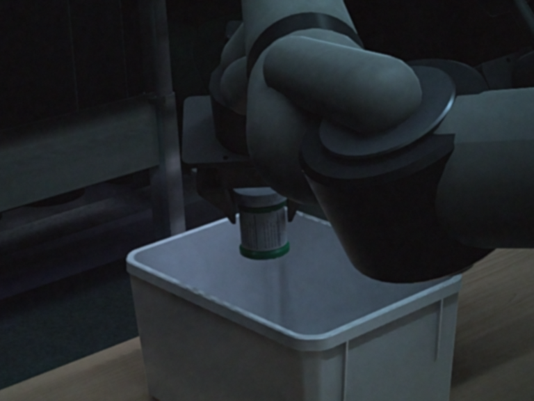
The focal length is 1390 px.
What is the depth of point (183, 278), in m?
1.21
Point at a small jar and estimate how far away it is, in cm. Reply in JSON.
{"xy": [261, 232], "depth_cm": 104.9}
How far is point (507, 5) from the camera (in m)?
1.08
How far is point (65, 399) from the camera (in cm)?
120.7
